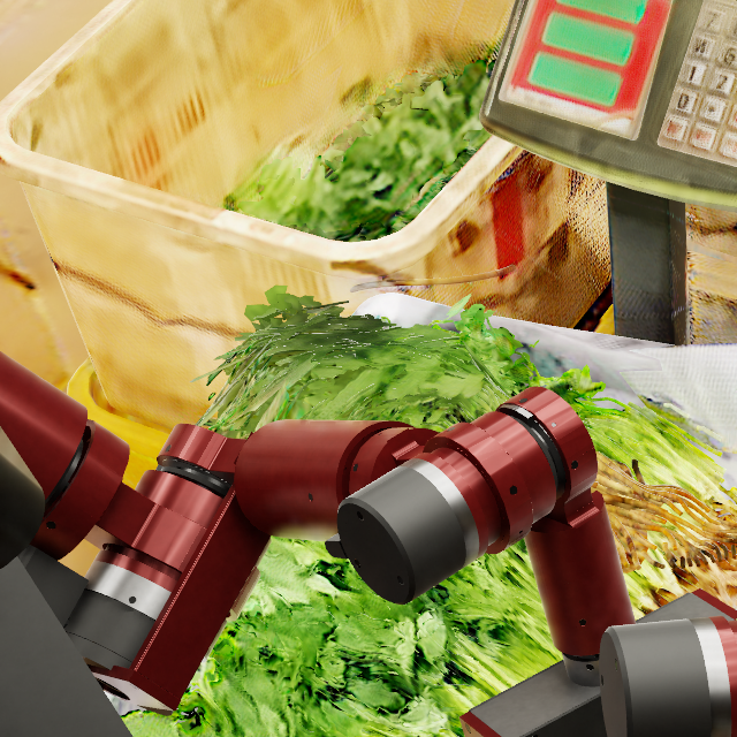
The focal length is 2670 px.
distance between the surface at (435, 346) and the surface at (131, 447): 91cm
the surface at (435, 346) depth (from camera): 181cm
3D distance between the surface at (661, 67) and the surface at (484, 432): 66cm
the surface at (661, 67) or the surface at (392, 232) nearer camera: the surface at (661, 67)
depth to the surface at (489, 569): 181cm
